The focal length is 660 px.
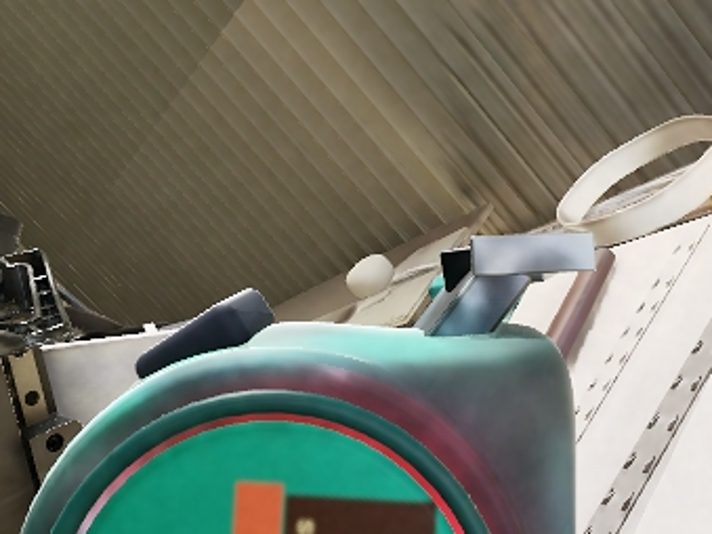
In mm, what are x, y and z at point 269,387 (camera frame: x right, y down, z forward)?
(-9, 13, 72)

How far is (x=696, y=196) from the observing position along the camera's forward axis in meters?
0.840

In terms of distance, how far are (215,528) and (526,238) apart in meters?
0.049

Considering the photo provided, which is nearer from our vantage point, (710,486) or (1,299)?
(1,299)

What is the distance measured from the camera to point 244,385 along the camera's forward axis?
0.072 meters

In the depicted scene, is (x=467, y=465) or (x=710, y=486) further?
(x=710, y=486)

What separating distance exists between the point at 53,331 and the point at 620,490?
1.009 feet

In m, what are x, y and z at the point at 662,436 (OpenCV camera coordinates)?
(0.168, 0.092, 0.373)

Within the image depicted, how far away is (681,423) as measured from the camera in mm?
373

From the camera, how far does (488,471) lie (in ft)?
0.242

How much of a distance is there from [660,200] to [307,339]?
0.864 m

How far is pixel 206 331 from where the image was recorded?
0.084 meters

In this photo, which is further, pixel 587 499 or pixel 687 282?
pixel 687 282

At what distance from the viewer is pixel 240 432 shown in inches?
2.81

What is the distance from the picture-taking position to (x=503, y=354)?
8.1cm

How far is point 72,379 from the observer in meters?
0.282

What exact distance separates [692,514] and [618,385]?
13.9cm
